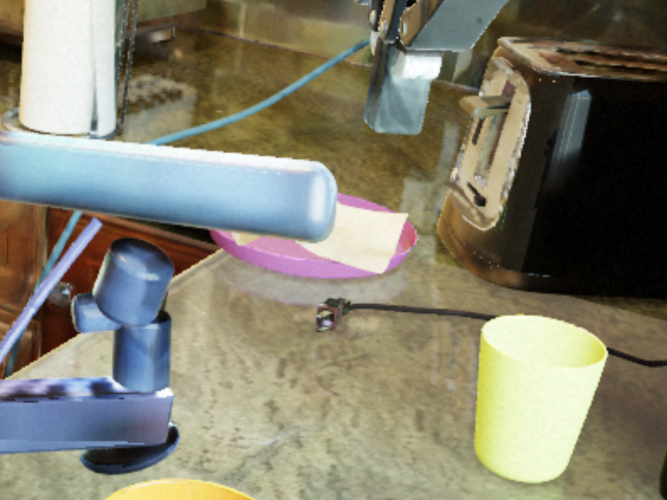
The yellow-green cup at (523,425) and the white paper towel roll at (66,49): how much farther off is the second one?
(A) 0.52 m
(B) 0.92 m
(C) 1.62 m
A
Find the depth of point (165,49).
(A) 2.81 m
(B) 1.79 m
B
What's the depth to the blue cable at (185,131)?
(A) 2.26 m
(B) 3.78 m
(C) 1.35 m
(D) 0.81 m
C
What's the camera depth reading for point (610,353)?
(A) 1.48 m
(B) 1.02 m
B
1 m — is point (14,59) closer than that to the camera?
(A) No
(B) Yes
A
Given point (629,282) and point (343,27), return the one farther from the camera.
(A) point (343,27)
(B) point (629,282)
A
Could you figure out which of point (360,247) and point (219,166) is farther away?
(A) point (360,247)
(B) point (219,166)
A
